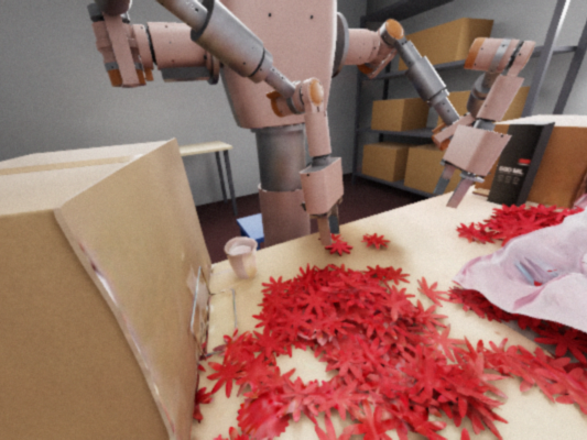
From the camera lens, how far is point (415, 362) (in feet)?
1.119

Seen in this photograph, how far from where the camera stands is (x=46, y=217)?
0.144 meters

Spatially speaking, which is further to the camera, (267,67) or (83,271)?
(267,67)

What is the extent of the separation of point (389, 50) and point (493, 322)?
0.809m

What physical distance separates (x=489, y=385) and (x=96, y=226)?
451 mm

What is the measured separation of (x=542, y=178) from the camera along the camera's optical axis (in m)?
0.781

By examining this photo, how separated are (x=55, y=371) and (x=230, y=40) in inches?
16.18

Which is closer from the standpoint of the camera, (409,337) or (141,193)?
(141,193)

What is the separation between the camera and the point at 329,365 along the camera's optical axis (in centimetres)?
34.2

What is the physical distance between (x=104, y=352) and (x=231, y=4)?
670mm

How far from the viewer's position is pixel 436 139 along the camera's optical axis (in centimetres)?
80.7

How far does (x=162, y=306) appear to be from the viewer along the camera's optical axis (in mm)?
255

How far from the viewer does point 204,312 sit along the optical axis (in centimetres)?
42.5

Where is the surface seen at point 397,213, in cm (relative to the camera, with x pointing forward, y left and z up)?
(78.4, -31.1, 1.8)

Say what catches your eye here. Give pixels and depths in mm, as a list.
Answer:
- pinkish cup (241, 268): 506 mm
- black box (507, 180): 777 mm

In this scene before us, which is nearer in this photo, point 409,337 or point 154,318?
point 154,318

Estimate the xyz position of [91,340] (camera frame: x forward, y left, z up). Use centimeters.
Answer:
(18.3, 15.9, -9.5)

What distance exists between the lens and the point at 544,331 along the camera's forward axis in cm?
38.1
